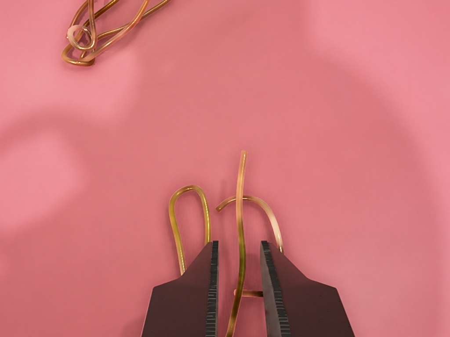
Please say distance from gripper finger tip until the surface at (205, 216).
roughly 0.6 in

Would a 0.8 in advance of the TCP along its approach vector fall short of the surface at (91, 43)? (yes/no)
yes

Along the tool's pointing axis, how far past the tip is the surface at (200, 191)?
roughly 0.5 in

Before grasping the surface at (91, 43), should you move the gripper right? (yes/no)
no

